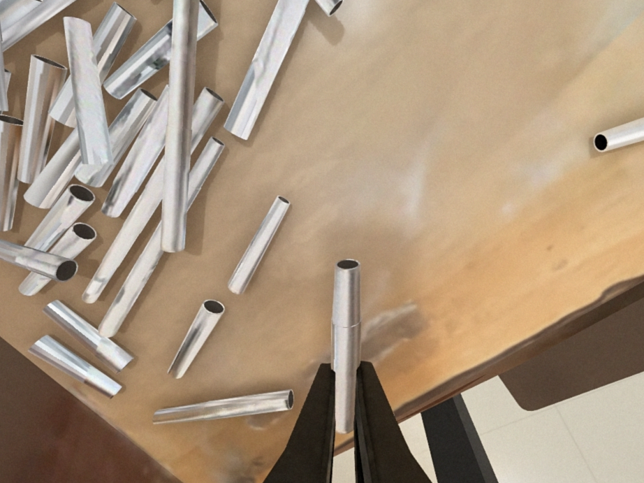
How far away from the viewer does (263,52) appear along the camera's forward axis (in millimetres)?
89

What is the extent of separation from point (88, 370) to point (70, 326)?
24mm

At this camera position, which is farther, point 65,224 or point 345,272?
point 65,224

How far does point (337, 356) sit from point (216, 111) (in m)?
0.085

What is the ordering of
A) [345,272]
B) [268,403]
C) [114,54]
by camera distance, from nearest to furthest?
[345,272], [114,54], [268,403]

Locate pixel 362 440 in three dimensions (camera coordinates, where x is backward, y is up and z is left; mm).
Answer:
(-64, -43, -9)

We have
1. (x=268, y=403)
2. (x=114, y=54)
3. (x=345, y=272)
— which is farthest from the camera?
(x=268, y=403)

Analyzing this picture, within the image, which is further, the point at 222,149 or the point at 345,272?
the point at 222,149

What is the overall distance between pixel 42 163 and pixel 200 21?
0.076 m

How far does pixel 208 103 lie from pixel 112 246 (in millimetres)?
65

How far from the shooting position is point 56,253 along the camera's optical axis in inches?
4.55

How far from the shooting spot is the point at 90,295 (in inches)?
4.81

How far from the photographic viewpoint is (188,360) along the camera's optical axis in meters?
0.128

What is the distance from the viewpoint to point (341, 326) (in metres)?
0.081

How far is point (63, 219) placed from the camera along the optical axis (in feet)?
0.368

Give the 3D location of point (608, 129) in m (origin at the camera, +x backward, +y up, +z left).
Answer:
(-0.090, 0.035, -0.090)

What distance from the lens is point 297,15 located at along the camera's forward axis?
3.42 inches

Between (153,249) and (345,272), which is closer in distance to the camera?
(345,272)

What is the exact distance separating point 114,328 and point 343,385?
0.098 m

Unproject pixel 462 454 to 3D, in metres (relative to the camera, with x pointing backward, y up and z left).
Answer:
(-0.275, -0.200, -0.132)

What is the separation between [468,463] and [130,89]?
35.8 centimetres

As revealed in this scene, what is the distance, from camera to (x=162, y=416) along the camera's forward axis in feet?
0.455

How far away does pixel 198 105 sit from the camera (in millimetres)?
95
